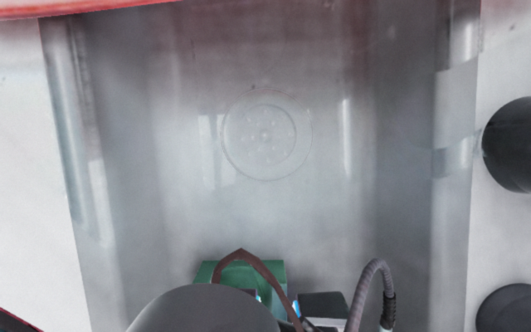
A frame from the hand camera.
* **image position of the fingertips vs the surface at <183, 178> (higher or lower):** Lower.
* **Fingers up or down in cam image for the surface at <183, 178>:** Up.
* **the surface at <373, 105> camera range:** 0.153m.
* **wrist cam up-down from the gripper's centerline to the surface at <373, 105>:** 0.121m up.
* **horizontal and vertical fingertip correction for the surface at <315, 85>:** 0.027m to the right / 0.136m up.
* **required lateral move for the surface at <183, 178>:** Left.
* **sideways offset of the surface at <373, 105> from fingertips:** 0.061m to the right.
